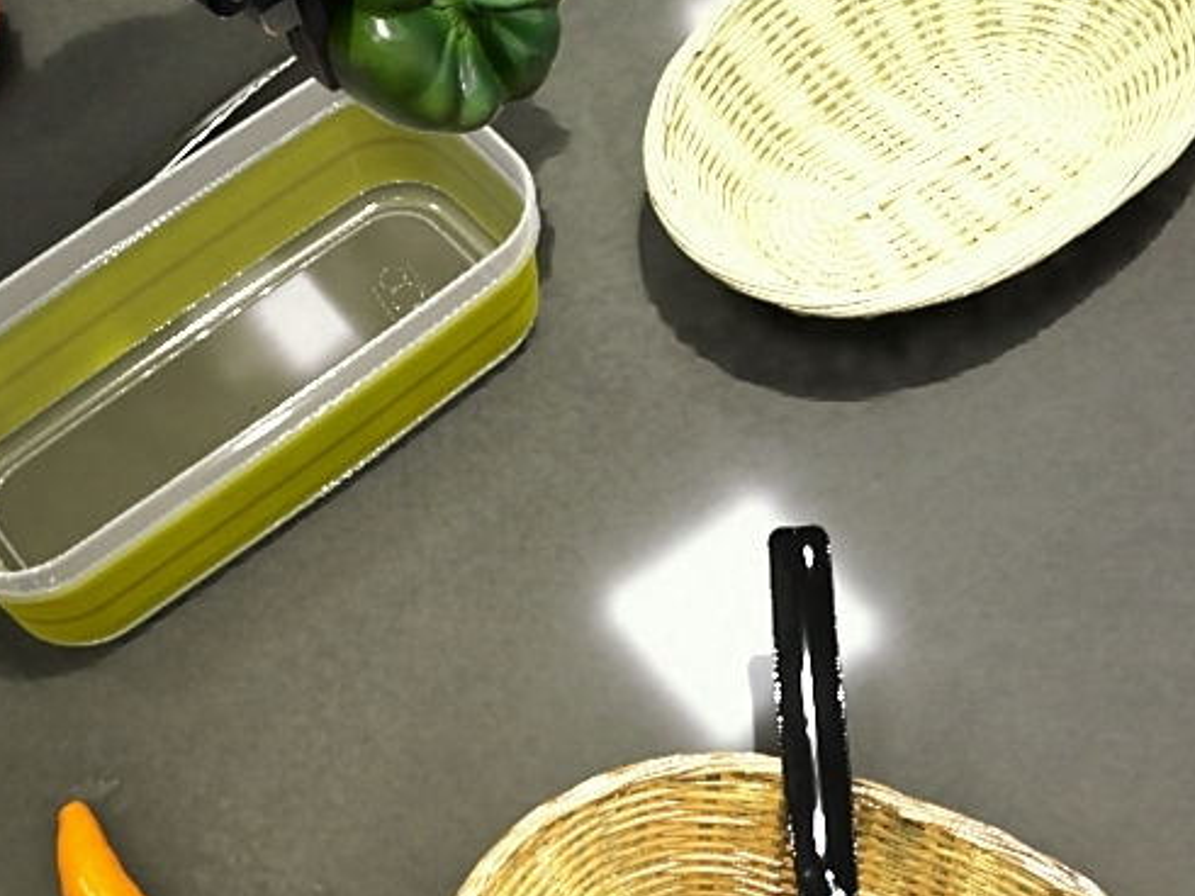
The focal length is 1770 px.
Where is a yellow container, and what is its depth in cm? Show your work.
Location: (166, 320)
Edge pixels: (121, 202), (322, 493)
Size in pixels = √((322 − 121)² + (493 − 202)²) = 354 px
Physical size ≈ 12.5 cm
Distance = focal length × physical size / size in pixels = 1770 × 12.5 / 354 = 62.5 cm
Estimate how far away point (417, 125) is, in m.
0.544
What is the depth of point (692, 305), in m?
0.656
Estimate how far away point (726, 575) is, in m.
0.599
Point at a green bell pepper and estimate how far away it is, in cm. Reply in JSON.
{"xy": [424, 32], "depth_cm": 52.9}
